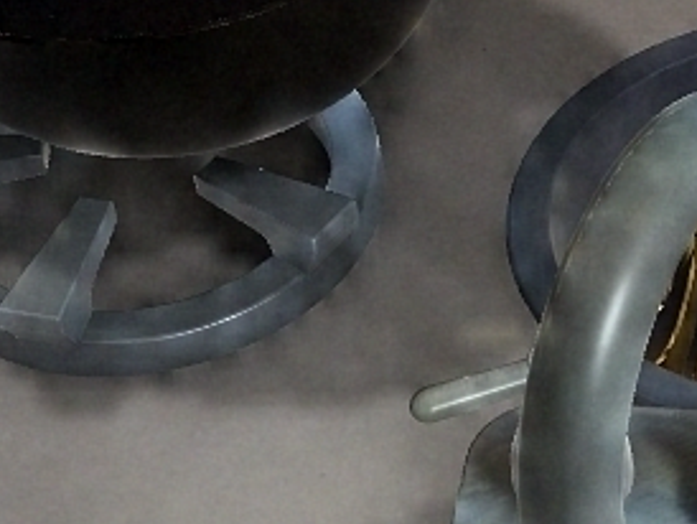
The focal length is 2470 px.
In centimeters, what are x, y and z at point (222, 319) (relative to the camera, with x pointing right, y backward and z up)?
(-3.2, -64.0, -1.5)

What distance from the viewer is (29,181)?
27.90 inches

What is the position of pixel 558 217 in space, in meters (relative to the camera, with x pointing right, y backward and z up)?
(0.058, -0.678, 0.012)

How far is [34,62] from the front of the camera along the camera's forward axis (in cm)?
60.8

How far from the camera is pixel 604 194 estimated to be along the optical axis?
432 millimetres

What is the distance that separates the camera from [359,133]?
2.248 feet

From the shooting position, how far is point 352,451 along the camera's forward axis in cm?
61.6

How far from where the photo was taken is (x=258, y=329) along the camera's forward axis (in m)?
0.647

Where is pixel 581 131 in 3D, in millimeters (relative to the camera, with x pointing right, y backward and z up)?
(65, -688, 37)

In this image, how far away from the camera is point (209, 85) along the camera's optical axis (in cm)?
61.2

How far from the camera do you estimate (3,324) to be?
636 mm

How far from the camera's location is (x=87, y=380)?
0.647 metres
